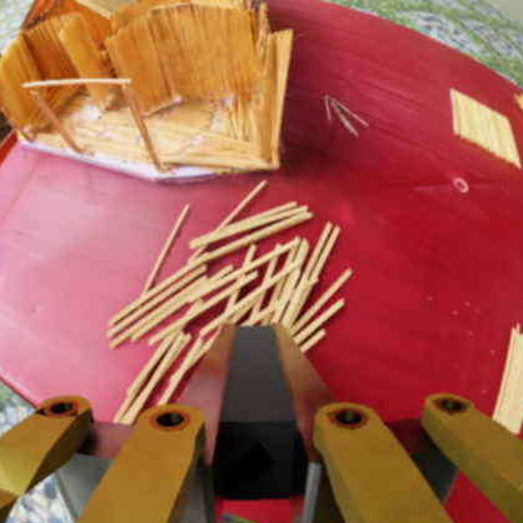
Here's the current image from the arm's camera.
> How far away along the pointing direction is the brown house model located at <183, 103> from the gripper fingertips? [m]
I'd say 0.076 meters.
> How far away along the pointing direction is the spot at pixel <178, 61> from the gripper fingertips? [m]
I'd say 0.047 meters.
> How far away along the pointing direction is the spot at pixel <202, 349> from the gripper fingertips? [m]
I'd say 0.018 meters.
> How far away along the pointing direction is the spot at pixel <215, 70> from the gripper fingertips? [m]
I'd say 0.054 meters.
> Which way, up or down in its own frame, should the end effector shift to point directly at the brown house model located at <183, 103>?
It's up in the gripper's frame.
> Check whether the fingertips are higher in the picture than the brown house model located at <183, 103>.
No.
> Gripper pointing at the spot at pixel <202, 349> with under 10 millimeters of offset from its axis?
No
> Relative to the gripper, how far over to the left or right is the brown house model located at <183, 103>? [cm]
Roughly 4.3 centimeters left.
